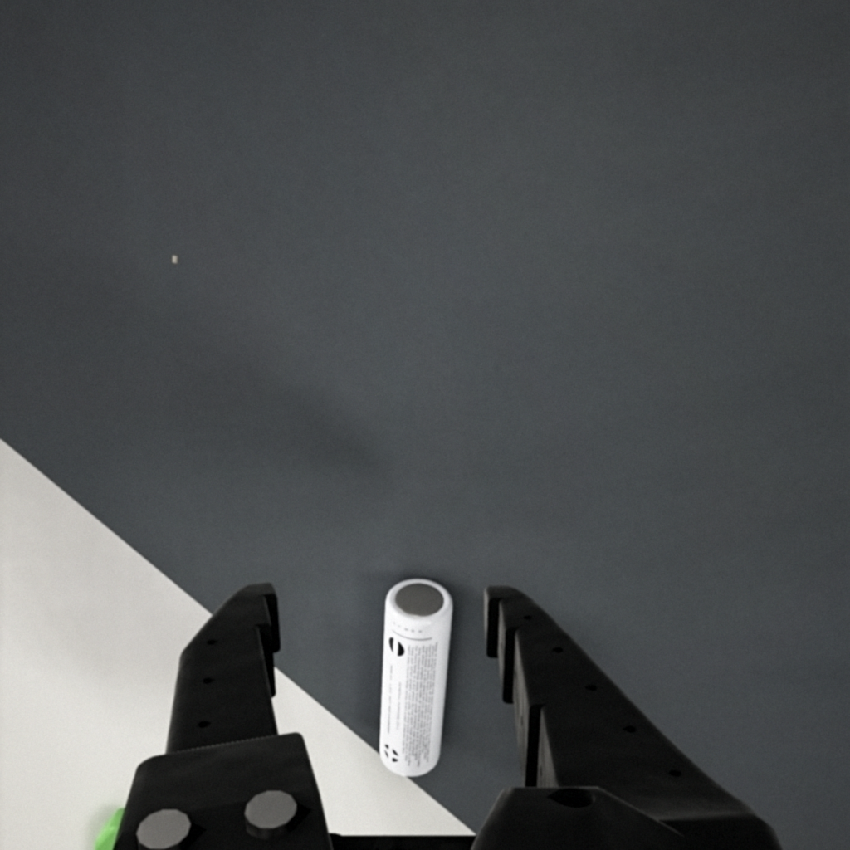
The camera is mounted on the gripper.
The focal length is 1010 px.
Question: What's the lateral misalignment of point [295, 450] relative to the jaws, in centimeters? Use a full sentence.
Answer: Compared with the fingertips, point [295, 450] sits off to the side by 2.1 centimeters to the left.

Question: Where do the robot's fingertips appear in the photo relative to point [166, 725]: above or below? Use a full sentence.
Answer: In the photo, the robot's fingertips are above point [166, 725].

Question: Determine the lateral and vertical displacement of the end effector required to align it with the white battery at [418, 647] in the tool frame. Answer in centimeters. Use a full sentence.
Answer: To line the gripper up with the white battery at [418, 647] in its own frame, it should move 0.4 centimeters to the right and 3.2 centimeters down.

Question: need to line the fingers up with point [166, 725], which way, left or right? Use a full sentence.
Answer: The side of the gripper that point [166, 725] is on is the left.

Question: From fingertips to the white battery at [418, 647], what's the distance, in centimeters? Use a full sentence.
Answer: The white battery at [418, 647] is located 4.4 centimeters from the end effector's fingertips.

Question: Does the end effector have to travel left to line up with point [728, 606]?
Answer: no

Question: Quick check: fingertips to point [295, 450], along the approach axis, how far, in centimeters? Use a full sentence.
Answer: Along the gripper's pointing direction, point [295, 450] lies ahead of the fingertips by 4.3 centimeters.

